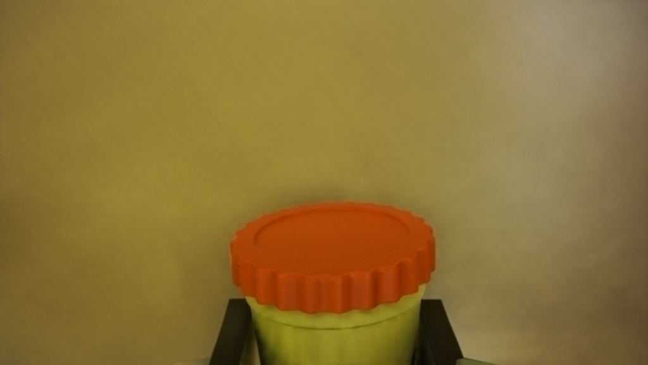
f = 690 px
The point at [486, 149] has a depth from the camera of 8.5 inches.
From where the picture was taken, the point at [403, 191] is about 8.5 inches away.
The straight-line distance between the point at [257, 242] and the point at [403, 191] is 2.7 inches.
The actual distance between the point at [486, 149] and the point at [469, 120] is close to 0.4 inches.
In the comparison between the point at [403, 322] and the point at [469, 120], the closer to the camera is the point at [403, 322].
